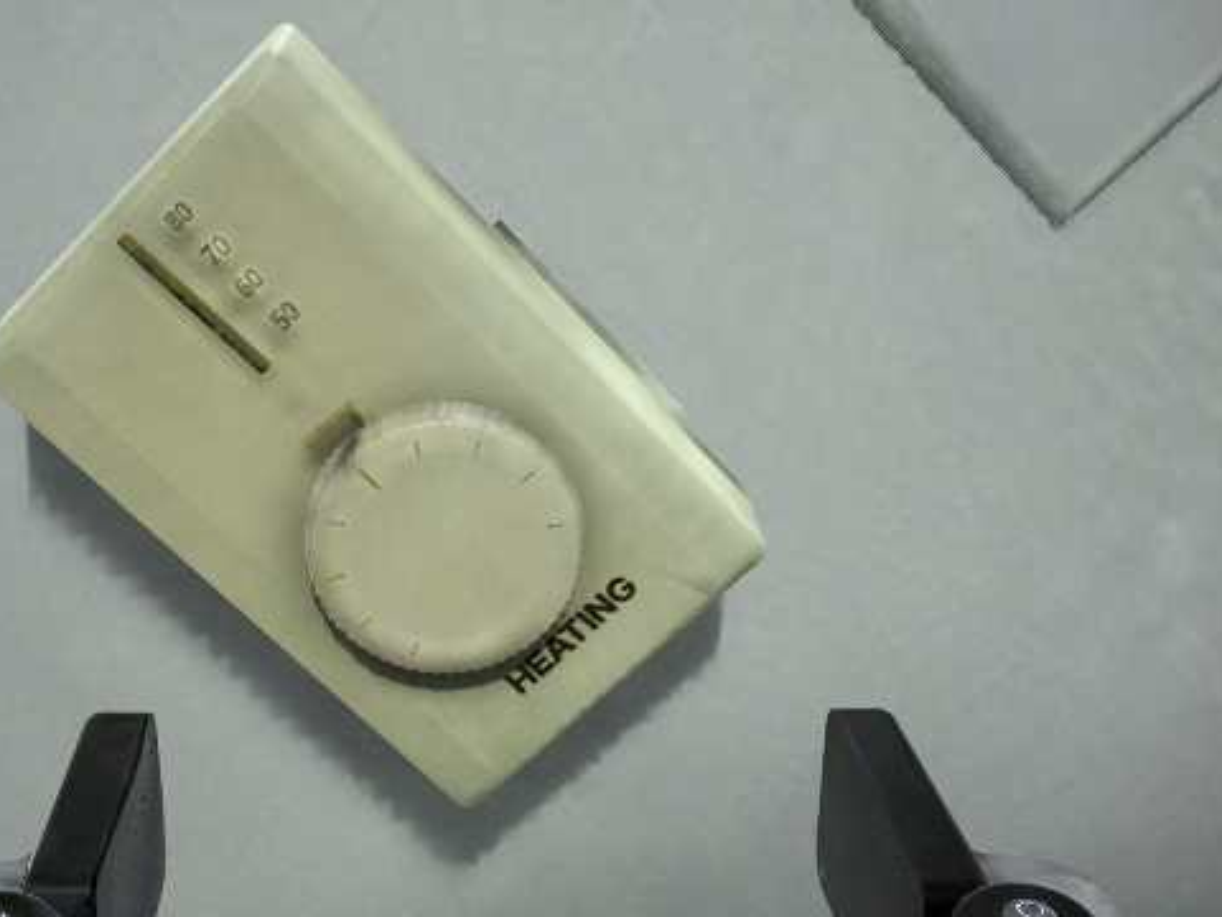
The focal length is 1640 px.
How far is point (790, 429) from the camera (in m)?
0.300
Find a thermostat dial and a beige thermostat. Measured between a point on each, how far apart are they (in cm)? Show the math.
Thermostat dial: pixel (472, 566), depth ≈ 25.7 cm
Beige thermostat: pixel (357, 289), depth ≈ 24.9 cm
Offset in the image plane ≈ 4.6 cm
Depth offset = 25.7 - 24.9 = 0.8 cm
Distance = sqrt(offset in the image plane^2 + depth offset^2) = sqrt(4.6^2 + 0.8^2) = 4.7 cm
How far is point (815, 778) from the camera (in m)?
0.324
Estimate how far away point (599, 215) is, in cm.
28.7
